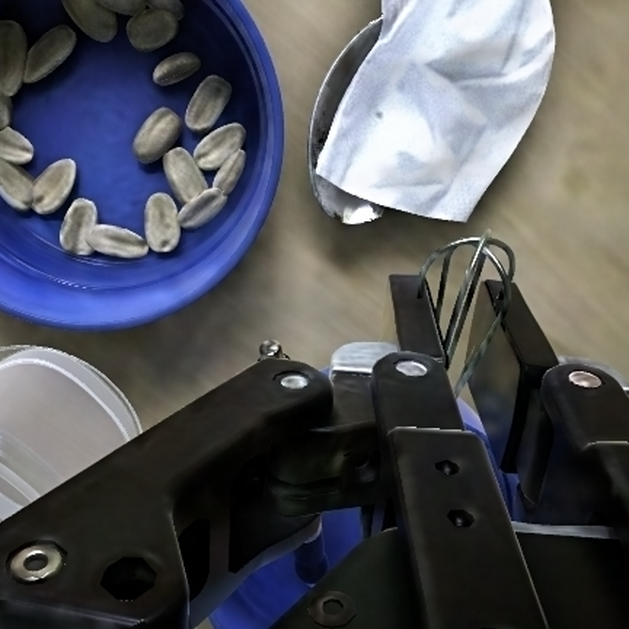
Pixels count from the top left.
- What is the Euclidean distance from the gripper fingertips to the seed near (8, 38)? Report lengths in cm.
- 15.9 cm
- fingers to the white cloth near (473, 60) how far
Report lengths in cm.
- 9.3 cm
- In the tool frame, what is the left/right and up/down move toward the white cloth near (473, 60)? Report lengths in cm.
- 1.7 cm to the right / 4.0 cm up
